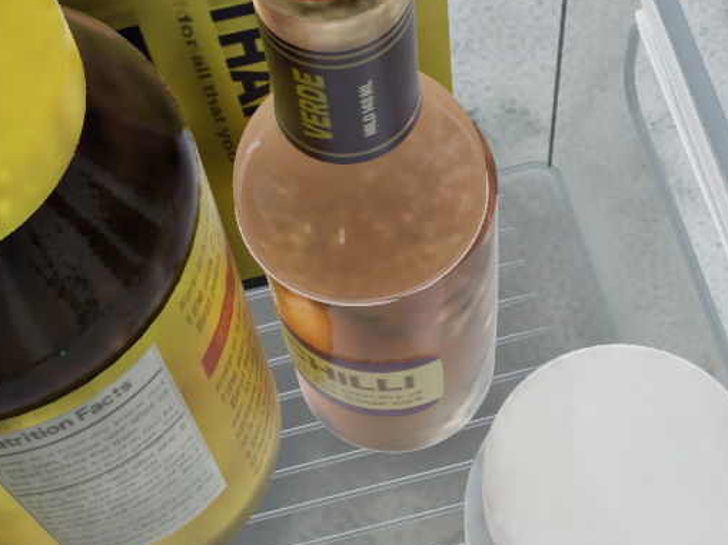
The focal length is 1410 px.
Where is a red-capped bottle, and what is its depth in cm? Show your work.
Pixel: (416, 295)
Edge pixels: (236, 218), (489, 147)
Size in pixels = √((489 − 236)² + (218 − 147)²) = 263 px
Real size ≈ 4.9 cm
Depth = focal length × real size / size in pixels = 1410 × 4.9 / 263 = 26.3 cm
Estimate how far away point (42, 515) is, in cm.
27.3
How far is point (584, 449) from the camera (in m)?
0.24
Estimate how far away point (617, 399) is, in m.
0.24
